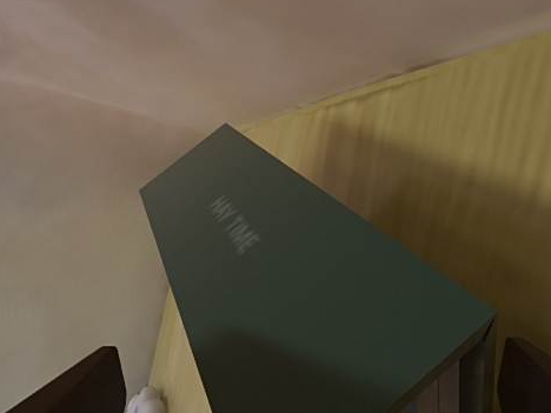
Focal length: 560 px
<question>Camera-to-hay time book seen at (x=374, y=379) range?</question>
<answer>3.3 in</answer>
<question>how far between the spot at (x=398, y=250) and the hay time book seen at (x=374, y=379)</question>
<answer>1.1 in</answer>
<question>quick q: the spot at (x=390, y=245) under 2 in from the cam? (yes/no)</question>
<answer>no</answer>
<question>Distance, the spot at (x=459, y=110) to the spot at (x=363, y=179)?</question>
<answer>2.1 in</answer>
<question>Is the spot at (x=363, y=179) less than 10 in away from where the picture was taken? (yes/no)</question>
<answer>yes</answer>
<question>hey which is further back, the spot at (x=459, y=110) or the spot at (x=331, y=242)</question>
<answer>the spot at (x=459, y=110)</answer>
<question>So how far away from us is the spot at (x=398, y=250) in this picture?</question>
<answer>4.1 in</answer>
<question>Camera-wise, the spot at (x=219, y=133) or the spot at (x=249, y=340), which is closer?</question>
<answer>the spot at (x=249, y=340)</answer>
